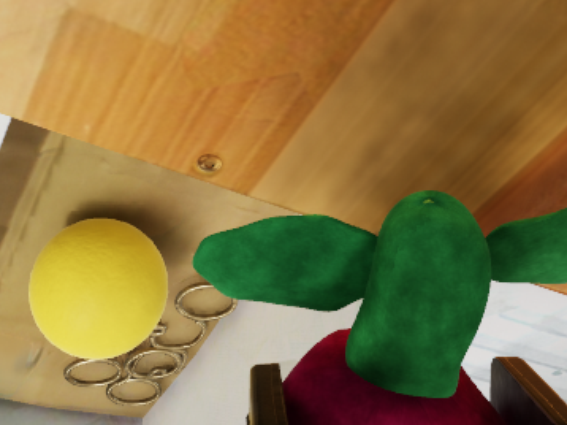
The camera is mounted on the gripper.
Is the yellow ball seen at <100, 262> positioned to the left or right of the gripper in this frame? Left
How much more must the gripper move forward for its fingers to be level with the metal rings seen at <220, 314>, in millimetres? 236 mm
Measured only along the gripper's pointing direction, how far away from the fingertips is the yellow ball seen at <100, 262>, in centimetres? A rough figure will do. 14 cm
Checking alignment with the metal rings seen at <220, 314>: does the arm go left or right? Left
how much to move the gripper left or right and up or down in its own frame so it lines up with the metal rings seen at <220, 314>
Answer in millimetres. Left by 45 mm and down by 63 mm
